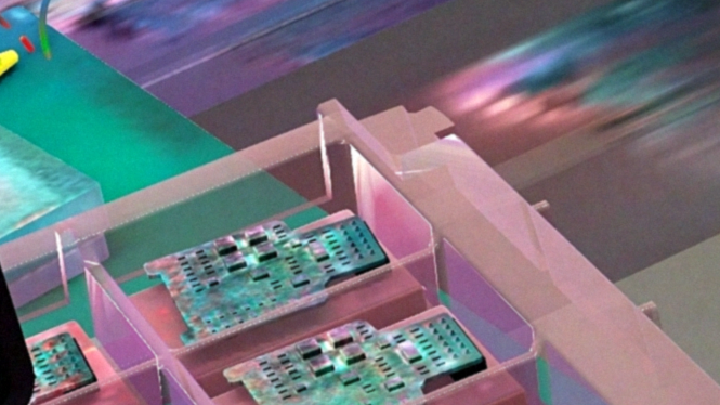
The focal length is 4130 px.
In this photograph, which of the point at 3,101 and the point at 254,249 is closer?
the point at 254,249

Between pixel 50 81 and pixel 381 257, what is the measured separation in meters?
0.282

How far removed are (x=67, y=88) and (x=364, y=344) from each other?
31.3 centimetres

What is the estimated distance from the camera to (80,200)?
1387mm

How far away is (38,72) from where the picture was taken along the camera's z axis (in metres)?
1.523

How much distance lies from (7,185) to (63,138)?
80 mm

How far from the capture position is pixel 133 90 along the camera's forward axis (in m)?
1.496

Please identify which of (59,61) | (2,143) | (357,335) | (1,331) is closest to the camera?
(1,331)

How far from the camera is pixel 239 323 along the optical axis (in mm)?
1250

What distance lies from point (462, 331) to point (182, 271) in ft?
0.342

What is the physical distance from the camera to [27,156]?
1.414 meters

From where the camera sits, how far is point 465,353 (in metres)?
1.212

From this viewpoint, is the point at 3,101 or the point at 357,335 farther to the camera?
the point at 3,101

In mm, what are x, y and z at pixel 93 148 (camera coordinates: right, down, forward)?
(-94, -19, 1465)

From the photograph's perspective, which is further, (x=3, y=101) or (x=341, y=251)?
(x=3, y=101)

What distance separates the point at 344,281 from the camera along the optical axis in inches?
50.06

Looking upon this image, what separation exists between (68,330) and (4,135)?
0.164m

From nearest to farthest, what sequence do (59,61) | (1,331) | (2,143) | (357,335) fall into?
(1,331), (357,335), (2,143), (59,61)

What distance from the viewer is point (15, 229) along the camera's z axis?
4.511 feet

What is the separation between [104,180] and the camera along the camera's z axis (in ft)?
4.741

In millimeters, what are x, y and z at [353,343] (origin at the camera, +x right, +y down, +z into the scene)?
(-2, 42, 1228)

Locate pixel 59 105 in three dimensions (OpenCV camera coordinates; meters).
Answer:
(-0.109, -0.035, 1.498)

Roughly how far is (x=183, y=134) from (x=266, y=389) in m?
0.260
